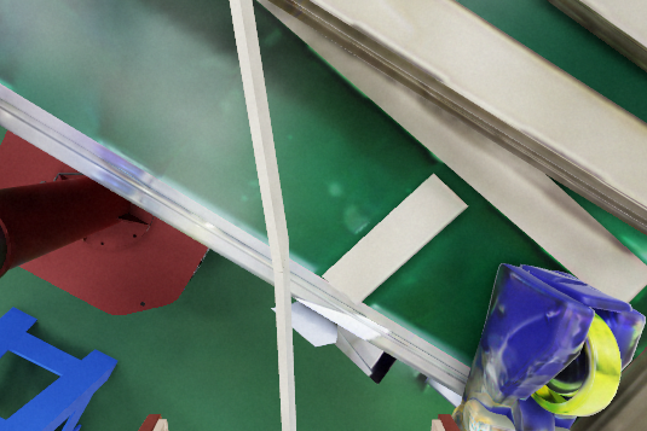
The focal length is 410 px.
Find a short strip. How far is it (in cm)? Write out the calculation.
Pixel: (416, 228)
Opposite edges: (339, 290), (451, 189)
Size in the image = √((451 - 339)² + (290 - 189)²) = 151 px
Actual size ≈ 14.5 cm
Depth = focal length · actual size / size in the image = 410 · 14.5 / 151 = 39.4 cm
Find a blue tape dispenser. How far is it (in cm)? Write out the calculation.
Pixel: (513, 403)
Opposite edges: (476, 351), (614, 395)
Size in the image = √((614 - 476)² + (395 - 351)²) = 145 px
Actual size ≈ 12.5 cm
Depth = focal length · actual size / size in the image = 410 · 12.5 / 145 = 35.3 cm
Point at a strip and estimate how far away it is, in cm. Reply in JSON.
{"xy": [536, 192], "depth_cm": 39.1}
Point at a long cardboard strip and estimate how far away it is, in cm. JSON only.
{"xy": [265, 175], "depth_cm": 13.4}
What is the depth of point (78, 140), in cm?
37.9
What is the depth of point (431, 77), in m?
0.314
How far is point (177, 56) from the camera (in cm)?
36.3
